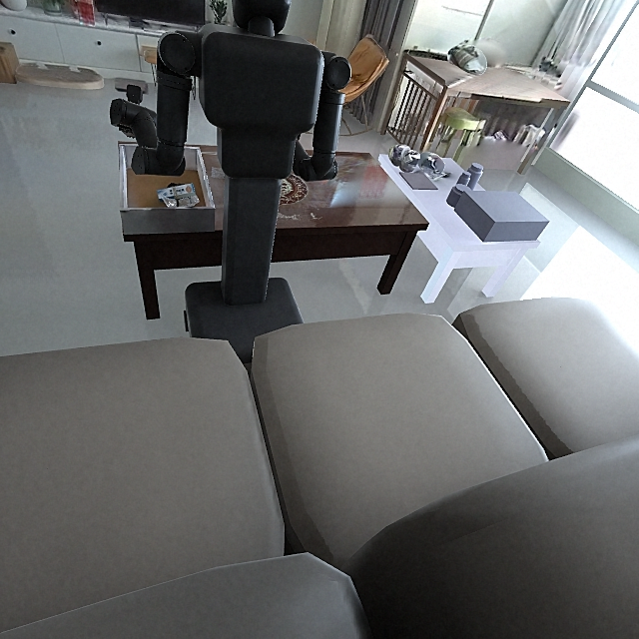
The surface at x=617, y=629 and the surface at x=517, y=240: how much farther off is the second one, in mm?
Answer:
about 1664 millimetres
Is the surface at x=283, y=424 at less than 2000 millimetres from the camera?
Answer:
yep
Give me the range from the camera to the surface at x=148, y=142. In mm, please.
Answer:
about 1250 millimetres
Which is at less depth: the surface at x=65, y=537 or the surface at x=292, y=107?
Answer:
the surface at x=65, y=537
Has the surface at x=389, y=470 got more than 610 millimetres of space between it and the camera?
Answer:
yep
Give an estimate of the distance between the surface at x=617, y=629 and the surface at x=517, y=240. In mm, please.
Answer:
about 1988 millimetres
